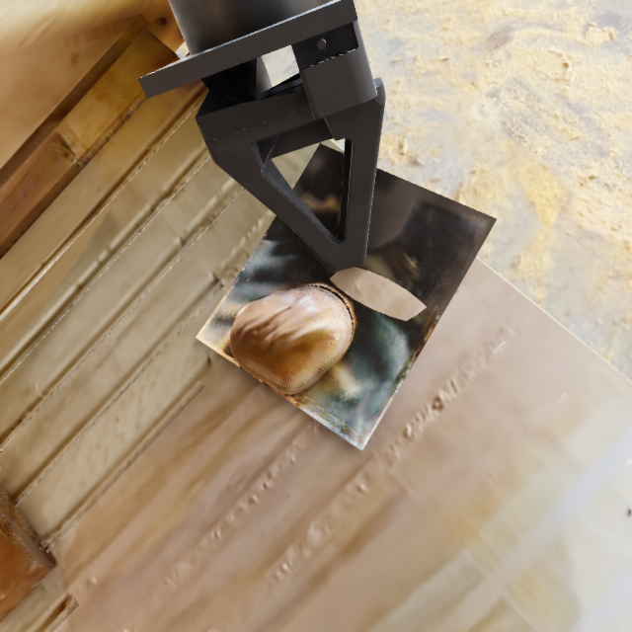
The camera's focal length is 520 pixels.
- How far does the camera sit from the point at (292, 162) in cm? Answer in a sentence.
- That's 26.2 cm.
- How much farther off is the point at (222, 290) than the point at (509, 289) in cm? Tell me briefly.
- Looks like 4.1 cm.
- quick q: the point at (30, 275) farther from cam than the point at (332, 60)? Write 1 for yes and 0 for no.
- 1
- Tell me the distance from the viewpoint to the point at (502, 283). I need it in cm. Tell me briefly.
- Close to 21.9 cm.
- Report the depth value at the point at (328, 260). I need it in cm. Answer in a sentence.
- It's roughly 23.3 cm from the lens.
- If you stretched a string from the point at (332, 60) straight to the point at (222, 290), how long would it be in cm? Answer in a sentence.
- That's roughly 13.5 cm.
